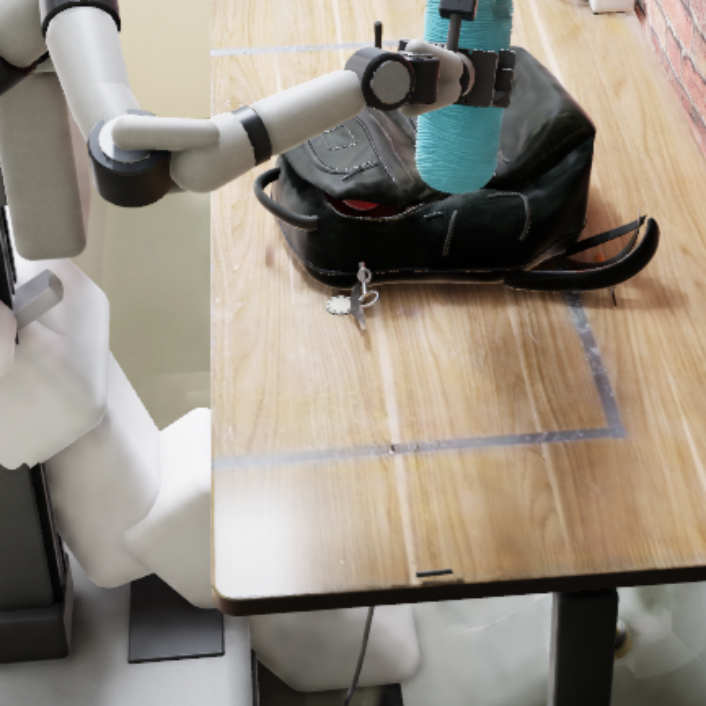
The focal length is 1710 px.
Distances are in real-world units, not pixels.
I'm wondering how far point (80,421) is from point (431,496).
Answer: about 68 centimetres
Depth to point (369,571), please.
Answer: about 187 centimetres
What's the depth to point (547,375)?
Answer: about 213 centimetres
